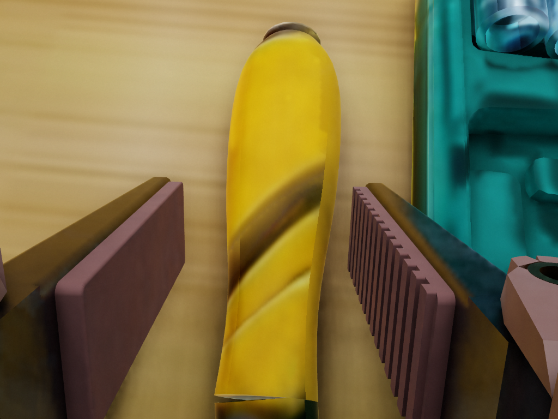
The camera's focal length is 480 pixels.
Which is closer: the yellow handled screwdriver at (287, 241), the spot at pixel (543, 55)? The yellow handled screwdriver at (287, 241).
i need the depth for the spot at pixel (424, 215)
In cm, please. 8.1 centimetres.
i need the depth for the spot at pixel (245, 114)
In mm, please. 116 millimetres.
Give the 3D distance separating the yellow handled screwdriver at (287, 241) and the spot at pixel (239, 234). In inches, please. 0.4 inches.
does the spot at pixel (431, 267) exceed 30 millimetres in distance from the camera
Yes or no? Yes.
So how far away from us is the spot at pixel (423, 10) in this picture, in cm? 14.6 centimetres.
